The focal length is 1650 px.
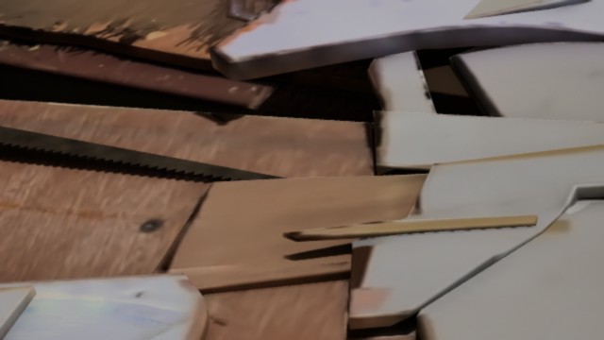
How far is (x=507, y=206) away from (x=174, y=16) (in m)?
0.266

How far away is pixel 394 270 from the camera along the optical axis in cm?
53.8

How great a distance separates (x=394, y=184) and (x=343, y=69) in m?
0.129

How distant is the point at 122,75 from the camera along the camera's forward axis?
75.1 cm

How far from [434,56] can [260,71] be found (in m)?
0.076

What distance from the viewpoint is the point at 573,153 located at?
0.570 metres

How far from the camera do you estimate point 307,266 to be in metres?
0.557

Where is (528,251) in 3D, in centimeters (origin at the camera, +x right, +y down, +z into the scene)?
(7.4, 2.7, 53.7)

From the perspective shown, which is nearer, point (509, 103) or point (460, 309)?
point (460, 309)

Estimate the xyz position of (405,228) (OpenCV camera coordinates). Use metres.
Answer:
(0.035, 0.019, 0.553)

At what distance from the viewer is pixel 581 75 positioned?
0.634m

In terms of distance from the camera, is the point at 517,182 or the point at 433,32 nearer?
the point at 517,182

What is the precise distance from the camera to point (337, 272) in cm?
55.2

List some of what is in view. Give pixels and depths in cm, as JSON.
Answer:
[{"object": "tan splinter", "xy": [357, 231], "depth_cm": 55.5}, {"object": "narrow white scrap", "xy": [390, 88], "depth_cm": 64.2}]

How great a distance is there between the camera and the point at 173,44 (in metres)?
0.750

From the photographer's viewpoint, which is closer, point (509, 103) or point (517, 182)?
point (517, 182)

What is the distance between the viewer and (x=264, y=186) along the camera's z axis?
0.602 m

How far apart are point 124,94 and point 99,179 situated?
11.6 cm
